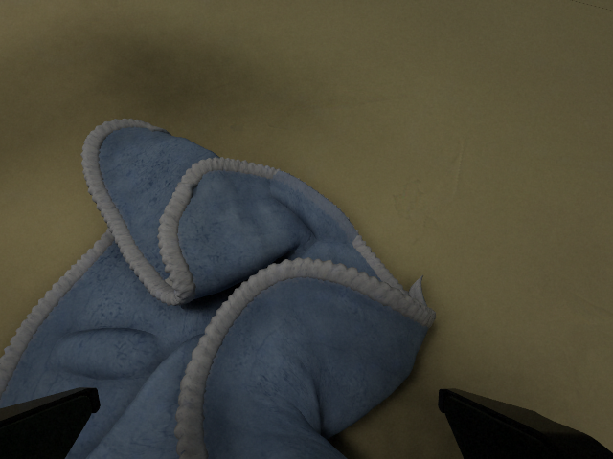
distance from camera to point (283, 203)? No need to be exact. about 0.19 meters
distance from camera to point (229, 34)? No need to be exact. about 0.32 meters
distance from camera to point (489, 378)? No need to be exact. about 0.16 meters
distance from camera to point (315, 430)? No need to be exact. about 0.12 meters
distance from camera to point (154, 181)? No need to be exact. about 0.19 meters
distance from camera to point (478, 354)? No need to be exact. about 0.16 meters
